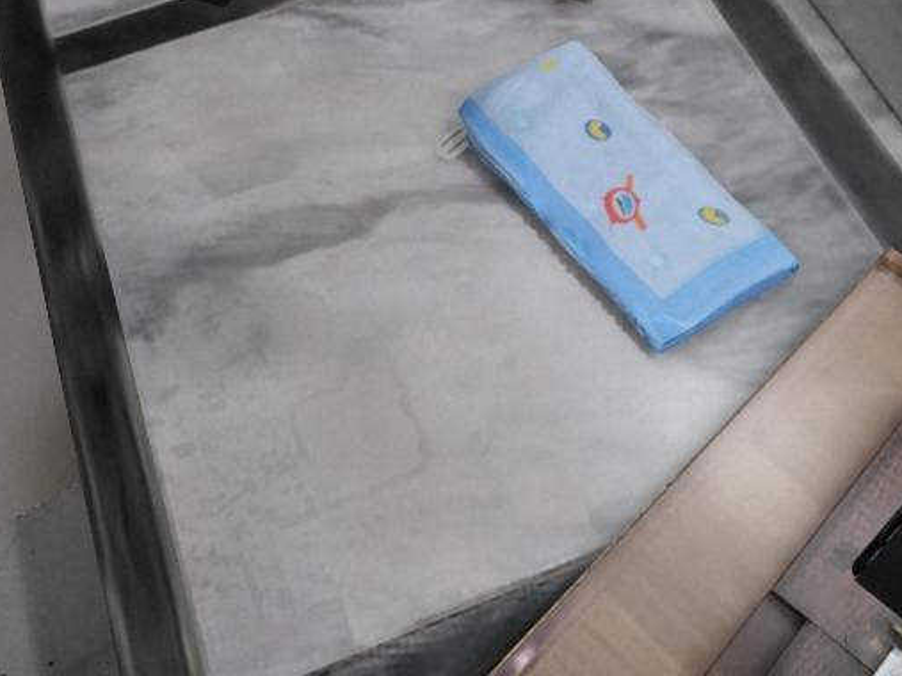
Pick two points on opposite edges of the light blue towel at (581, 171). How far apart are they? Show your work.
Physical span ≈ 25.3 cm
Edge pixels: (490, 80), (725, 313)
Span in the image = √((725 − 490)² + (313 − 80)²) = 331 px
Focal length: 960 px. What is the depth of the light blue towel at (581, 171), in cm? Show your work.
Distance = focal length × physical span / span in the image = 960 × 25.3 / 331 = 73.4 cm
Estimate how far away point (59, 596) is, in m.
0.879
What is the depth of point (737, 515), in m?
0.617
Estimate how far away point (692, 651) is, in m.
0.581
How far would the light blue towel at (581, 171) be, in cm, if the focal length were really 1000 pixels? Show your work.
Distance = focal length × physical span / span in the image = 1000 × 25.3 / 331 = 76.4 cm
